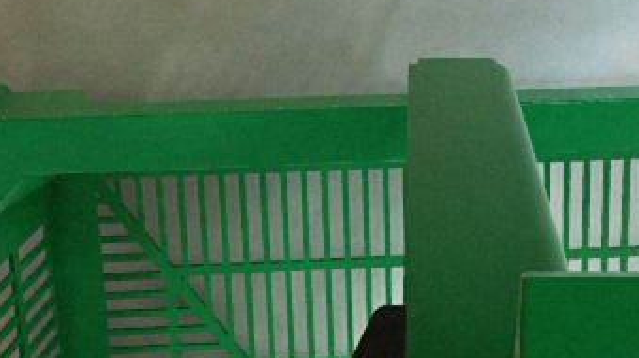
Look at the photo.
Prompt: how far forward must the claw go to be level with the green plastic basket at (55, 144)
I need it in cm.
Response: roughly 12.9 cm

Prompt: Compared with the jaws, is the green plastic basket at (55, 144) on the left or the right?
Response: left

